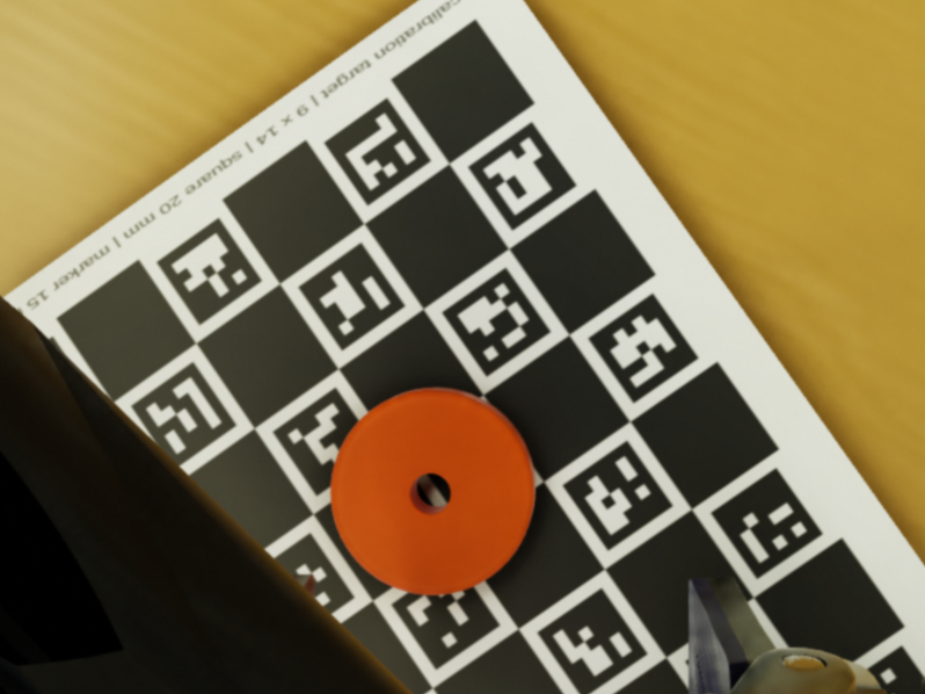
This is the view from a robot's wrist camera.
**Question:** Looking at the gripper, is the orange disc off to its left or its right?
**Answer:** left

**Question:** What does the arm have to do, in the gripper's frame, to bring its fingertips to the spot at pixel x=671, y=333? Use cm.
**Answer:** 3.0 cm right; 4.5 cm up; 3.6 cm forward

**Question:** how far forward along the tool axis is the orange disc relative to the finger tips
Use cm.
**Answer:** approximately 3.0 cm

